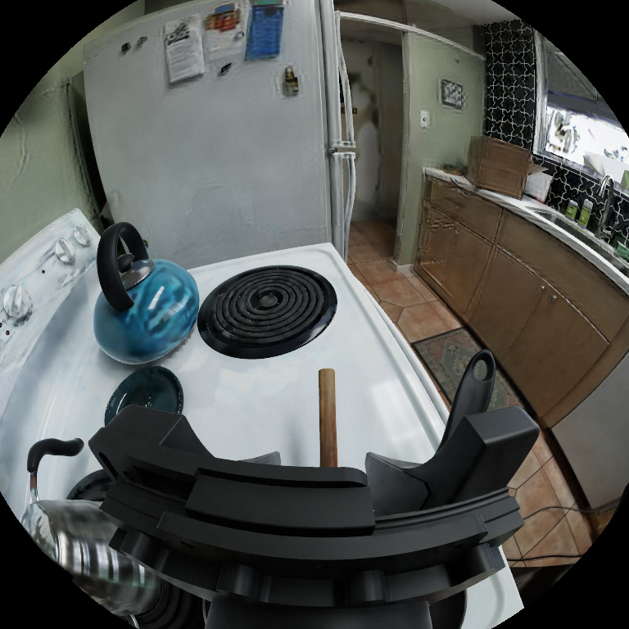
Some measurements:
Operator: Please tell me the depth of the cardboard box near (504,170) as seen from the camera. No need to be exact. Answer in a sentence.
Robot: I'd estimate 0.95 m.
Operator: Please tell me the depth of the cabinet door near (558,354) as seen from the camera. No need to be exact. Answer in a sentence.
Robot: I'd estimate 0.78 m.
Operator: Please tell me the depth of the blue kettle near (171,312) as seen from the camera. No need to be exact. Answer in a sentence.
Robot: I'd estimate 0.31 m.
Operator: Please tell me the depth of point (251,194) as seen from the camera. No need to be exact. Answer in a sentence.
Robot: I'd estimate 0.65 m.
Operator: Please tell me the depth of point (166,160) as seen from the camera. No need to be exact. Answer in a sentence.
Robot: I'd estimate 0.51 m.
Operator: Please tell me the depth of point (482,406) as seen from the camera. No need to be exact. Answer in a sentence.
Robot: I'd estimate 0.16 m.
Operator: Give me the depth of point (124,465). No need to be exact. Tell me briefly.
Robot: Around 0.03 m.
